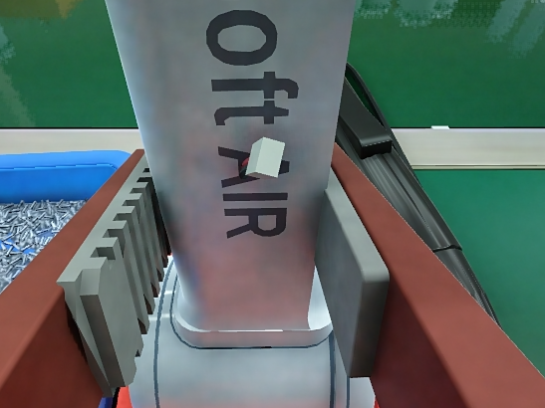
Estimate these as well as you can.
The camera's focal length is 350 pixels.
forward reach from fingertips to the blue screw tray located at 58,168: 108 millimeters.
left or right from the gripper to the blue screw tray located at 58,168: Left.
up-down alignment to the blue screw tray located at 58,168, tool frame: Down by 42 millimeters.
